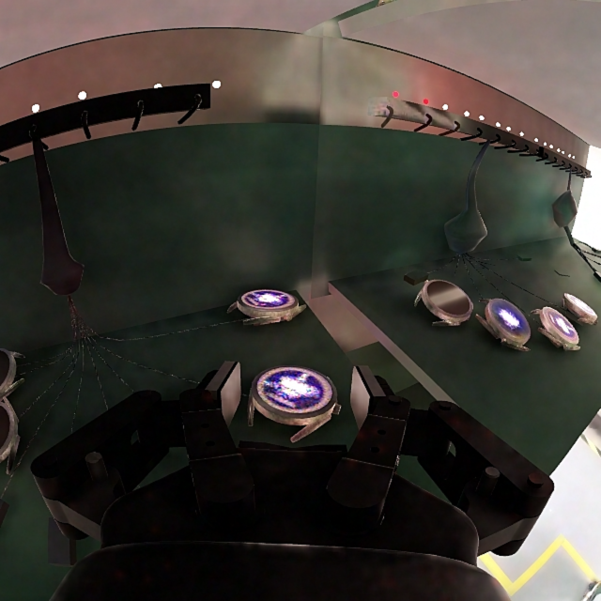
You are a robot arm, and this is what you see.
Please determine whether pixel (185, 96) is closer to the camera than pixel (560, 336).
Yes.
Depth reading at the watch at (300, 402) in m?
0.150 meters.
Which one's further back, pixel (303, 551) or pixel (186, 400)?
Pixel (186, 400).
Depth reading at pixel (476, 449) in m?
0.073 meters.
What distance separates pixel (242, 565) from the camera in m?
0.020 meters.
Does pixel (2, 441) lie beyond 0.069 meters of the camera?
Yes.
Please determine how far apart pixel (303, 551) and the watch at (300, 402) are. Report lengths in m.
0.130 meters.
